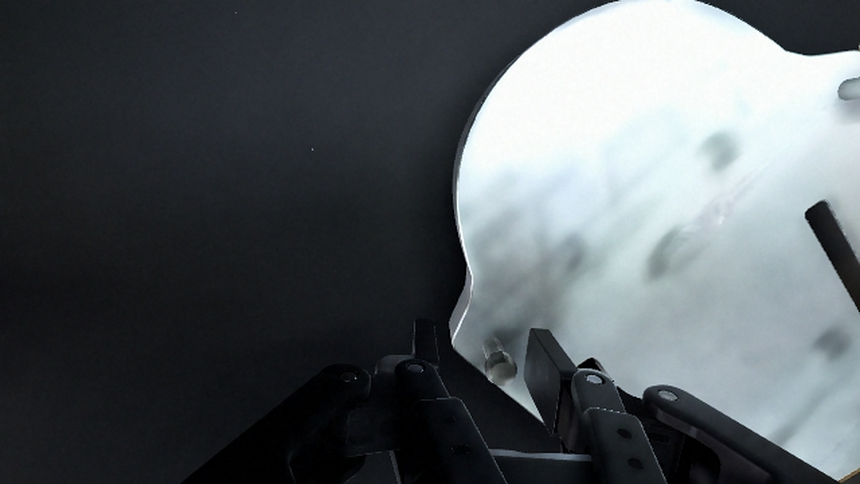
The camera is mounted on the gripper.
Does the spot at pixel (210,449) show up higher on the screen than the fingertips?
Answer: No.
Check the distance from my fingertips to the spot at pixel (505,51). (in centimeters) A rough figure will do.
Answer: 12 cm.
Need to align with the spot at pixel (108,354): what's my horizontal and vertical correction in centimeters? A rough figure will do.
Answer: 16 cm left / 2 cm down.
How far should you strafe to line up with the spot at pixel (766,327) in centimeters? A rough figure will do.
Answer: 12 cm right.
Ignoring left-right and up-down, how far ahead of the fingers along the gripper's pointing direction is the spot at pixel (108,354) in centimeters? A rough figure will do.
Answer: 3 cm.
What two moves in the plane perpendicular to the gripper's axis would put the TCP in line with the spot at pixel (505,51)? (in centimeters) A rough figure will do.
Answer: 1 cm right / 11 cm up.
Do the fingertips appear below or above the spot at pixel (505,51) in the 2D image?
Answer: Below.
